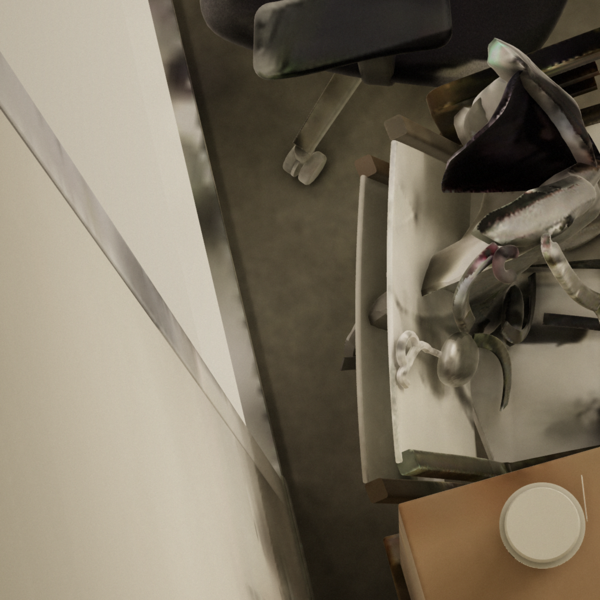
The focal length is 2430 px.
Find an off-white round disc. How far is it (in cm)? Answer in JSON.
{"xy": [554, 517], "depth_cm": 230.8}
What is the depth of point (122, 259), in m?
1.963
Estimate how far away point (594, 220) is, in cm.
318.8
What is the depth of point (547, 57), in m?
3.047
